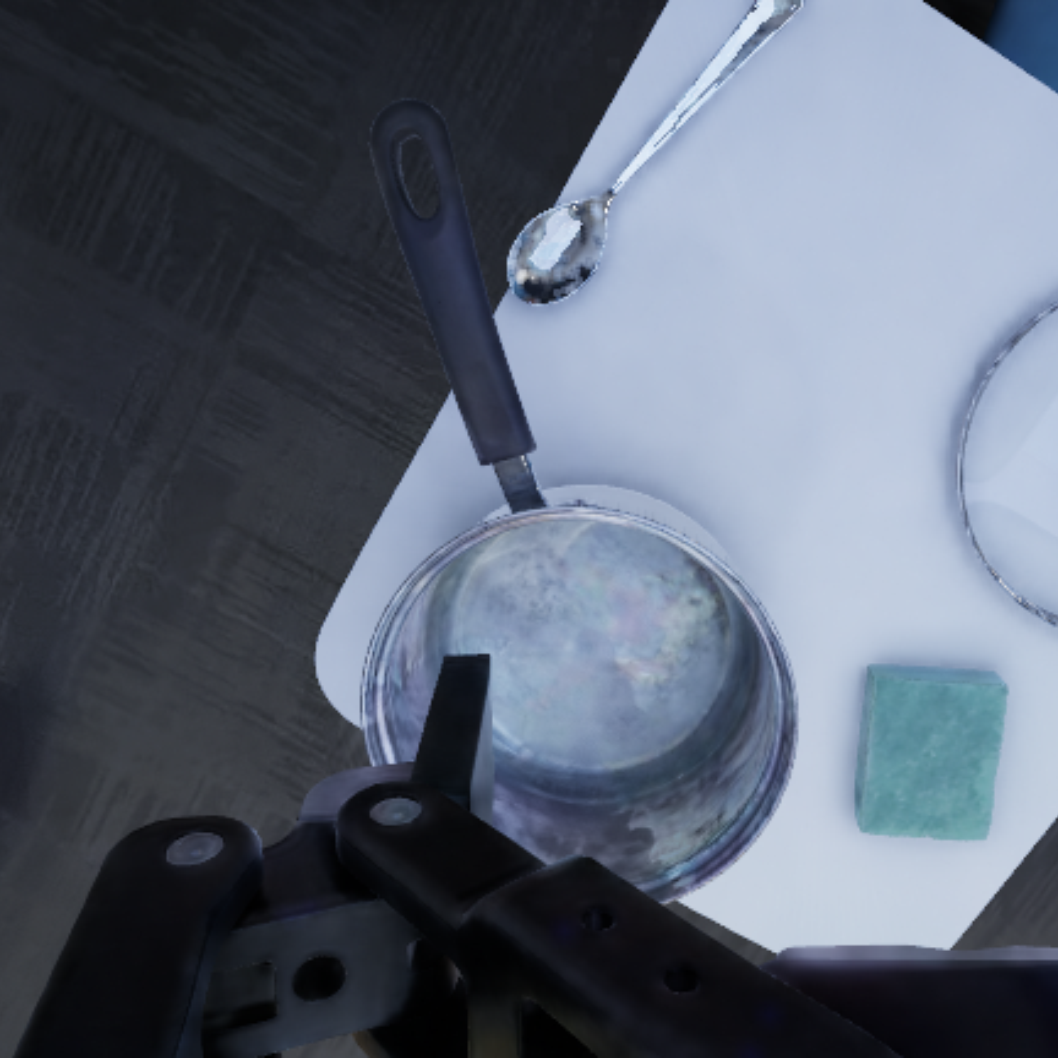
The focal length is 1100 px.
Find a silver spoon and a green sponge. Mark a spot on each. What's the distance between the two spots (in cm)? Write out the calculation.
Silver spoon: pixel (566, 255), depth: about 49.0 cm
Green sponge: pixel (939, 794), depth: about 51.9 cm
Difference across the image: about 30.4 cm
Depth difference = 51.9 - 49.0 = 2.9 cm
Straight-line distance = sqrt(difference across the image^2 + depth difference^2) = sqrt(30.4^2 + 2.9^2) = 30.5 cm
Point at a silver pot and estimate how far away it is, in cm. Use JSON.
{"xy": [633, 777], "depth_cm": 54.1}
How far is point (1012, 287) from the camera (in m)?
0.480
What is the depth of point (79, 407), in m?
1.179
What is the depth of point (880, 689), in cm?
51.1
